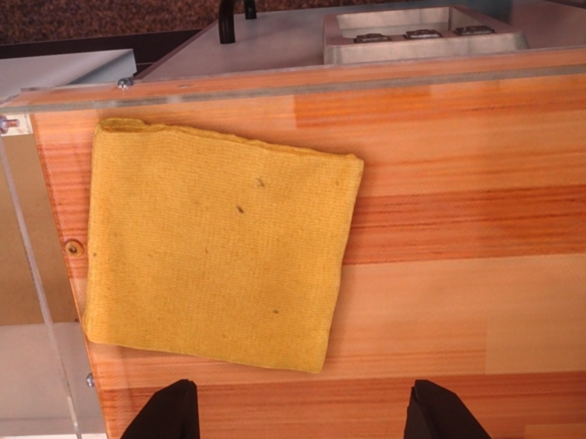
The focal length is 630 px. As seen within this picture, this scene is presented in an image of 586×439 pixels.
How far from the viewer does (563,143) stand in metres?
0.24

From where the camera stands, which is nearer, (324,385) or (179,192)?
(179,192)

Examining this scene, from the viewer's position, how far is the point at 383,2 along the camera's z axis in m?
0.71

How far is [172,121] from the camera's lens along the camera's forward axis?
24.1 centimetres

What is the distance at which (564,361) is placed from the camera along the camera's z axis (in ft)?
0.91

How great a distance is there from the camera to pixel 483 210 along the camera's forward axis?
250 millimetres

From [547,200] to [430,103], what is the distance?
6.2 cm

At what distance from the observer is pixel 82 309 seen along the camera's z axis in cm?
27.6

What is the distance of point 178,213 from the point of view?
0.806 ft

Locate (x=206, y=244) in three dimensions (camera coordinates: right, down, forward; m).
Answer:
(-0.034, 0.010, 0.251)

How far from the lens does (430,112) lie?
9.28 inches

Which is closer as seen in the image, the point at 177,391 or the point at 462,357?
the point at 177,391

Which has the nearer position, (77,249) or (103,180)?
(103,180)

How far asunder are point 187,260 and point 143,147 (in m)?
0.05

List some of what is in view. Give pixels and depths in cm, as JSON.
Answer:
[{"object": "yellow cloth", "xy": [174, 236], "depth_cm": 25.0}]

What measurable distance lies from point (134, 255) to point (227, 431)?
0.340 feet

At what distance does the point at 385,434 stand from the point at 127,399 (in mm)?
122

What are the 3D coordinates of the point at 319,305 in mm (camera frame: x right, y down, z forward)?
(11, 36, 260)
